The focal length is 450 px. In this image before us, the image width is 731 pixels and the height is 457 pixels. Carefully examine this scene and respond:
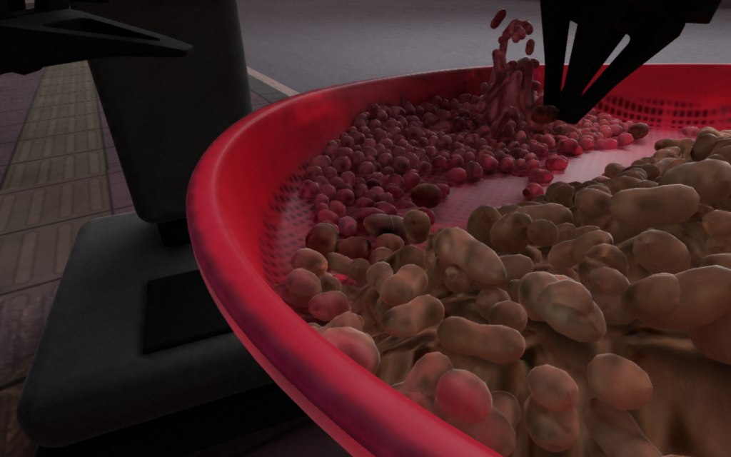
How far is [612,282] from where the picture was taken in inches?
4.47

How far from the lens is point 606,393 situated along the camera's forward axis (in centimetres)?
9.5

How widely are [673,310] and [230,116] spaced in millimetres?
537

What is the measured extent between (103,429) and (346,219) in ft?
1.459

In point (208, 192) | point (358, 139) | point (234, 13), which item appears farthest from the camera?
point (234, 13)

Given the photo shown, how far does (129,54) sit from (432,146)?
0.225 m

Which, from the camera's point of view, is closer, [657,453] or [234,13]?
[657,453]

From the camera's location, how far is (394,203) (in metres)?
0.294

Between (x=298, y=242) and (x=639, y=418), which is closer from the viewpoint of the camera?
(x=639, y=418)

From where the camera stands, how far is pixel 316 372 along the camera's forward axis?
0.086 meters

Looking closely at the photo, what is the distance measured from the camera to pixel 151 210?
0.574 m

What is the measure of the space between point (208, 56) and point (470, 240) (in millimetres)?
476

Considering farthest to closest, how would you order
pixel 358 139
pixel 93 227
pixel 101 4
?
pixel 93 227 → pixel 101 4 → pixel 358 139

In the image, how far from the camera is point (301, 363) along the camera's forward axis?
0.088 metres

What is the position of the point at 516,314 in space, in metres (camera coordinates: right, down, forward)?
(0.040, 0.023, 0.119)

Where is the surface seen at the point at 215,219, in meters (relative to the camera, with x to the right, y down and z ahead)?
(-0.050, -0.003, 0.150)

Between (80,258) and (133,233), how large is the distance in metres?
0.089

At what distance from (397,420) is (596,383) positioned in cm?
4.9

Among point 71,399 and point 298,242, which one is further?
point 71,399

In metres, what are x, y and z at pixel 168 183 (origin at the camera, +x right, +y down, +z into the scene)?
(-0.249, -0.057, 0.566)

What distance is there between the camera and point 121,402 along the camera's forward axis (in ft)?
1.638

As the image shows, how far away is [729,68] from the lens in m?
0.413

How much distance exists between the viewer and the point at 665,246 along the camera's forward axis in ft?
0.397
